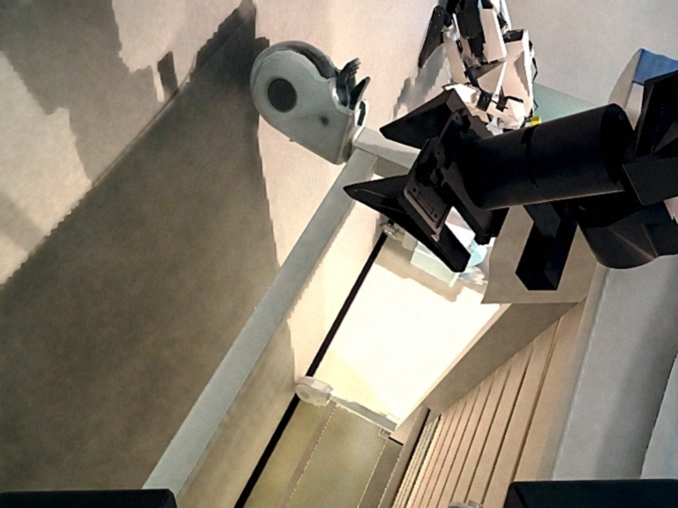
**what is distance of the surface at (552, 333) to the camera
Reply in plain English.**
It's about 73.9 cm away.

**Tell me if the surface at (559, 322) is farther away than the surface at (328, 409). Answer yes or no.**
no

**Work out how far the surface at (138, 450) is from the camera's viewpoint. Reply in plain English.**
It's roughly 84.4 cm from the lens.

